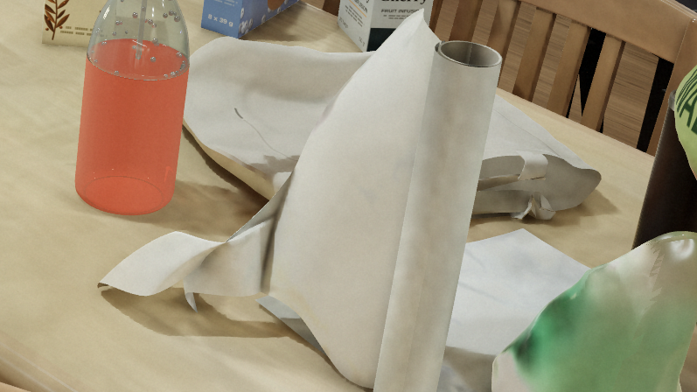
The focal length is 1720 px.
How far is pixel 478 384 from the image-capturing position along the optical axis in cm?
129.1

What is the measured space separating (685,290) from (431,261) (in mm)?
174

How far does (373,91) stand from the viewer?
121.3 centimetres

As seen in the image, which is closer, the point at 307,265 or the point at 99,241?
the point at 307,265

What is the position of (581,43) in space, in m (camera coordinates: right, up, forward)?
(0.259, 0.170, 1.908)

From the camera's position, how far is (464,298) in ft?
4.599

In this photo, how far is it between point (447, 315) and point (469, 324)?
0.558ft

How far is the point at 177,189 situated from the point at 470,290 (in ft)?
0.908

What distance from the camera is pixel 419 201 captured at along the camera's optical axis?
3.801ft

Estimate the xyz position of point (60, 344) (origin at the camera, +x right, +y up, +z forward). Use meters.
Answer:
(-0.209, -0.108, 1.258)

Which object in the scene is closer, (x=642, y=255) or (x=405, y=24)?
(x=642, y=255)

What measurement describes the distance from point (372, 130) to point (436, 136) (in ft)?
0.280

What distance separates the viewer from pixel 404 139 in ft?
3.887

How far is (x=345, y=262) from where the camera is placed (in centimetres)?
125.1

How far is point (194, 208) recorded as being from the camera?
1474 millimetres

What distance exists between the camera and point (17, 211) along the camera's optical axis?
4.668 ft
